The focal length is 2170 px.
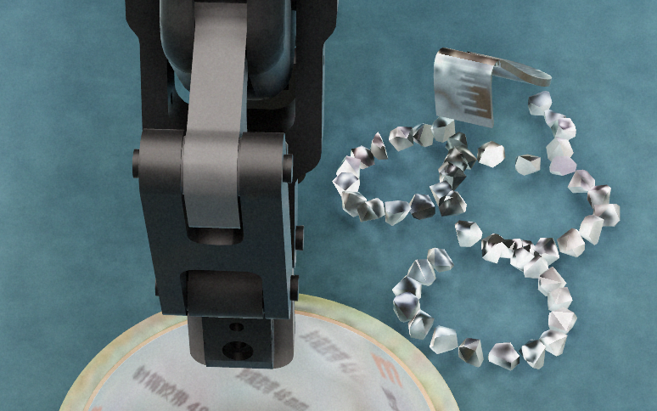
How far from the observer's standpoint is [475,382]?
0.54 metres

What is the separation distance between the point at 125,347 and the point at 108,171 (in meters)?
0.12

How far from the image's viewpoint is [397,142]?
1.933 feet

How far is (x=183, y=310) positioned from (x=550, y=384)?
158 millimetres

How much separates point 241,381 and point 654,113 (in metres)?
0.16

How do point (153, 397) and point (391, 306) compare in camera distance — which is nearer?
point (153, 397)

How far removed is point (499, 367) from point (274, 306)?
15.1 cm

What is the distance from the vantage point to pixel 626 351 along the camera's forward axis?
0.55m

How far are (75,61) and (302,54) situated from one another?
22.7cm

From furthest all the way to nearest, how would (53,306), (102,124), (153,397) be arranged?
1. (102,124)
2. (53,306)
3. (153,397)

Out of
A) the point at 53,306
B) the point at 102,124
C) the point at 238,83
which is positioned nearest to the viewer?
the point at 238,83

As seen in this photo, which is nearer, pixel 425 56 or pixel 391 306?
pixel 391 306

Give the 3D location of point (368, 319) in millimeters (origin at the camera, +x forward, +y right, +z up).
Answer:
(486, 9, -26)

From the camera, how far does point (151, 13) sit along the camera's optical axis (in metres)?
0.40

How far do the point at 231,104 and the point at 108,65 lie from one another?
25.2 centimetres

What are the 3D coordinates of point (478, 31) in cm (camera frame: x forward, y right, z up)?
(62.6, 4.3, 5.0)

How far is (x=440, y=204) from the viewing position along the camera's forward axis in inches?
22.64

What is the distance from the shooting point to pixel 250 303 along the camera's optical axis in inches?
15.99

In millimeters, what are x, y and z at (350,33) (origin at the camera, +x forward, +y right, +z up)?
(626, 6, 50)

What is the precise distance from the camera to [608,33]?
24.65 inches

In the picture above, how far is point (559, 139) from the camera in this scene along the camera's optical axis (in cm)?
58.7

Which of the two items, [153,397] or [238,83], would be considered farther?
[153,397]

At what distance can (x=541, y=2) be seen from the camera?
0.64m
